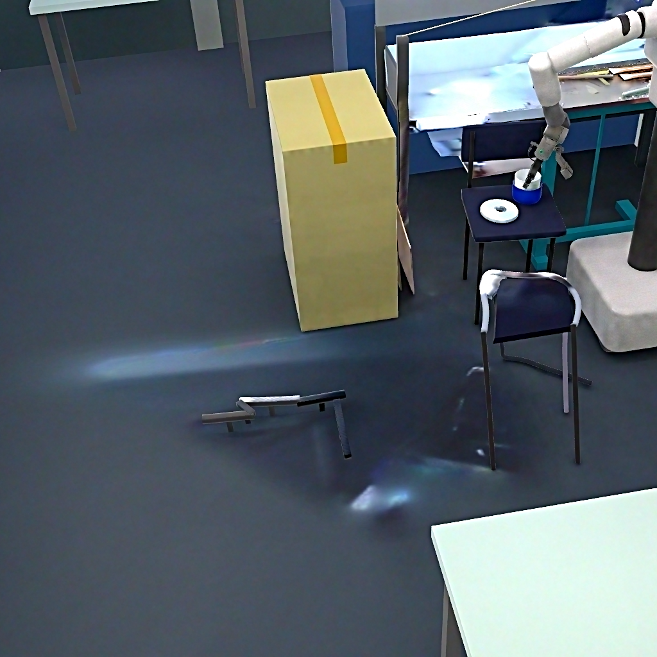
Q1. The white tape roll @ (489,208) vs the stool @ (545,316): is the first one farther from the camera?
A1. Yes

Q2. The cardboard box @ (333,276) vs the spot at (573,201): is the first one farther from the camera?
A2. No

Q3. The spot at (405,293) vs the spot at (392,192): is the first one farther from the camera?
A3. Yes

Q4. The spot at (201,326) vs the spot at (435,613): is the first one farther from the camera?
A4. Yes

Q5. how far between the cardboard box @ (333,276) and the stool @ (545,316)
A rough figure will do.
A5. ~97 cm

Q6. Has the chair @ (487,135) got more than 210 cm of space between it and the camera?
A6. Yes

Q7. What depth would a depth sensor at the camera report for the spot at (564,230)? A rough figure will do.
A7. ~332 cm

Q8. How far would I have to move to get from the chair @ (487,135) to the white tape roll @ (489,208) in a straight line? A rough figure will do.
A8. ~29 cm

